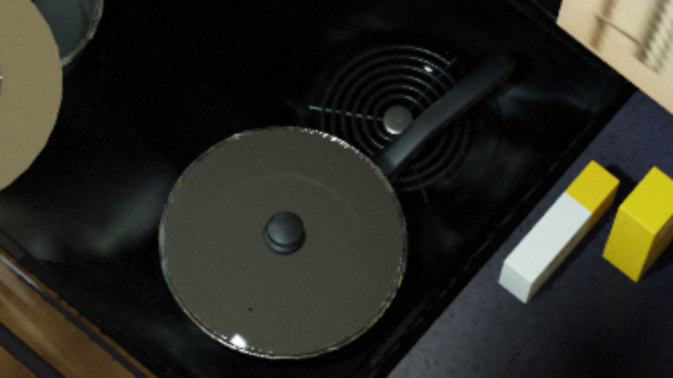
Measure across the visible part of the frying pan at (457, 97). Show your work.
True size ≈ 19.5 cm
Opposite edges: (380, 169), (508, 55)
Size in pixels = √((508 − 380)² + (169 − 55)²) = 171 px
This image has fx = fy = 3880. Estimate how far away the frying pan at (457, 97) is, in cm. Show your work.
Depth = focal length × true size ÷ size in pixels = 3880 × 19.5 ÷ 171 = 442.5 cm
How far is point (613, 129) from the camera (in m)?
4.46
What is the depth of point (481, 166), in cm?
438.9
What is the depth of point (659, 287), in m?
4.39
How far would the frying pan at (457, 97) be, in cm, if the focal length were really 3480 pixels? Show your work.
Depth = focal length × true size ÷ size in pixels = 3480 × 19.5 ÷ 171 = 396.8 cm
